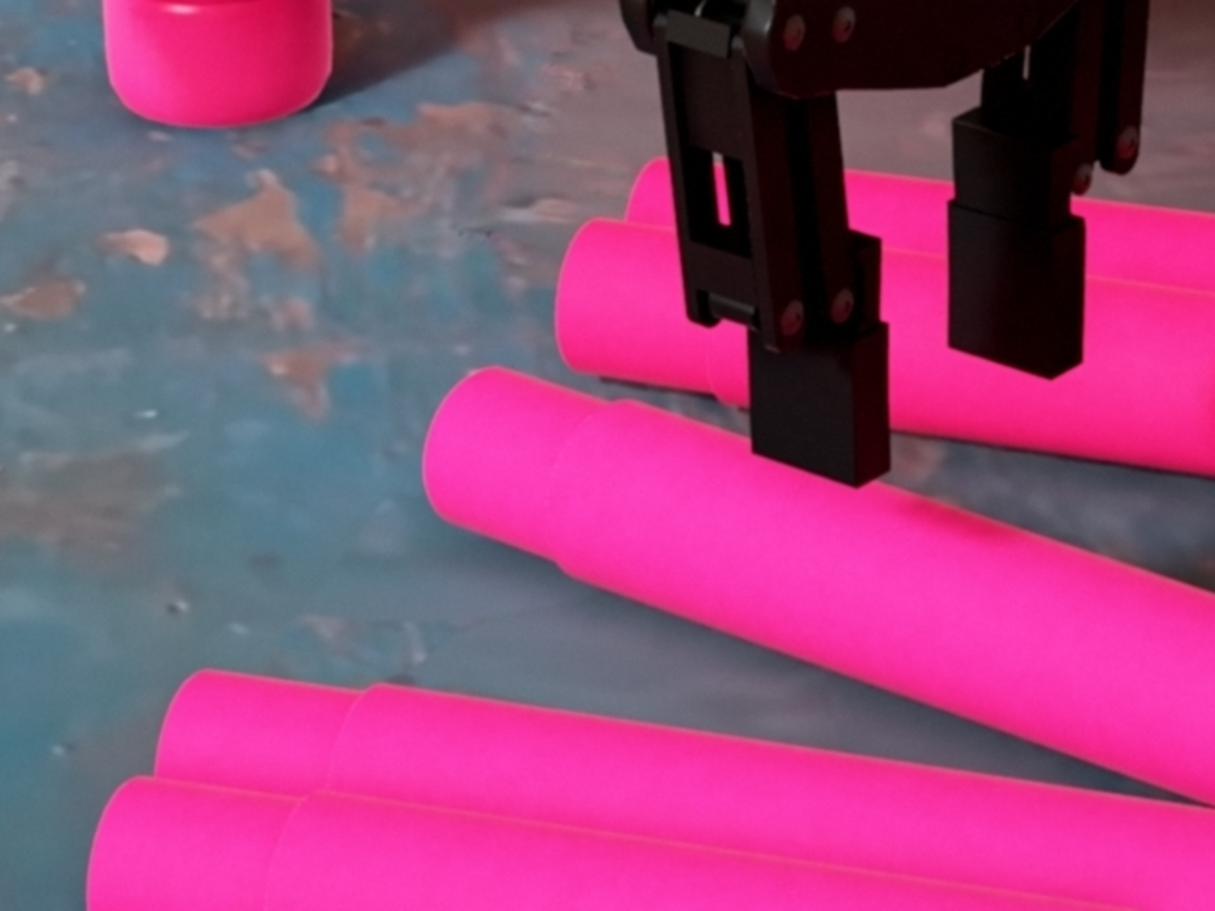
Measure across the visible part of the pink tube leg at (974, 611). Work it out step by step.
Real span ≈ 2.5 cm
Endpoints: (942, 709), (1004, 524)
Span in the image = √((1004 - 942)² + (709 - 524)²) = 195 px
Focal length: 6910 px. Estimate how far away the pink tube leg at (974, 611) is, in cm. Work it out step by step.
Distance from the camera = focal length · real span / span in the image = 6910 · 2.5 / 195 = 88.6 cm
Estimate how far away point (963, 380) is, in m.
0.98
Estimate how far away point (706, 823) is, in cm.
84.6
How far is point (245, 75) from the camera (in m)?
1.11
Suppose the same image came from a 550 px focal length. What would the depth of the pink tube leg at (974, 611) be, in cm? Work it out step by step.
Distance from the camera = focal length · real span / span in the image = 550 · 2.5 / 195 = 7.1 cm
